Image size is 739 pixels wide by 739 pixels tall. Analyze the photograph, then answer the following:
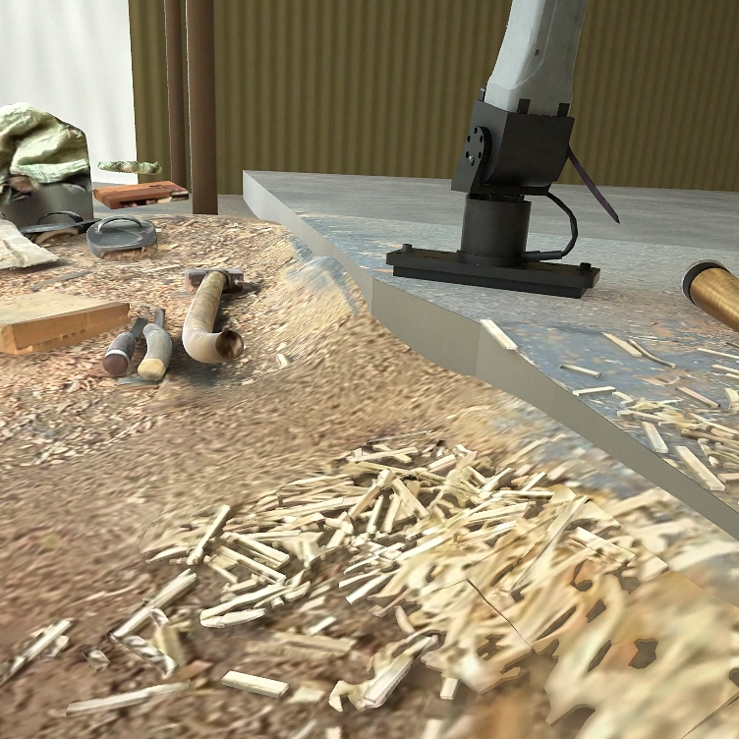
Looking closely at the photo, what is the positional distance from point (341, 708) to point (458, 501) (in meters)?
0.13

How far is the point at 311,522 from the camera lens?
0.37 metres

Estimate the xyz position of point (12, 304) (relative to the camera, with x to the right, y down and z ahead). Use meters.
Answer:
(-0.452, -0.083, 0.865)

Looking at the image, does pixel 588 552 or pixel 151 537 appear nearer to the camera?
pixel 588 552

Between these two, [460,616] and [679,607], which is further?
[460,616]

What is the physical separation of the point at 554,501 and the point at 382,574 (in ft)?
0.28

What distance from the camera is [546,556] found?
27.4cm

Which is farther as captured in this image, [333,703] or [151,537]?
[151,537]

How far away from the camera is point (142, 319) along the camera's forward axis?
2.922ft

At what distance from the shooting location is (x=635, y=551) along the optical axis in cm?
25.6

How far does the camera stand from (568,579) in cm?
25.8

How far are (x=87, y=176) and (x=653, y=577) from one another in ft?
5.37

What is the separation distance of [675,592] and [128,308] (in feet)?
2.61

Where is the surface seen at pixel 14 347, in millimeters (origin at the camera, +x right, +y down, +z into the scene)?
(-400, -25, 770)

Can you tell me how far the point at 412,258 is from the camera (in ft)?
2.16

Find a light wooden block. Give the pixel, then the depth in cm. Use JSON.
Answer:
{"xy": [41, 315], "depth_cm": 81.4}

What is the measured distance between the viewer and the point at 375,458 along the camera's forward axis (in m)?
0.43

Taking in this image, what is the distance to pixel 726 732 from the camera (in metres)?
0.18
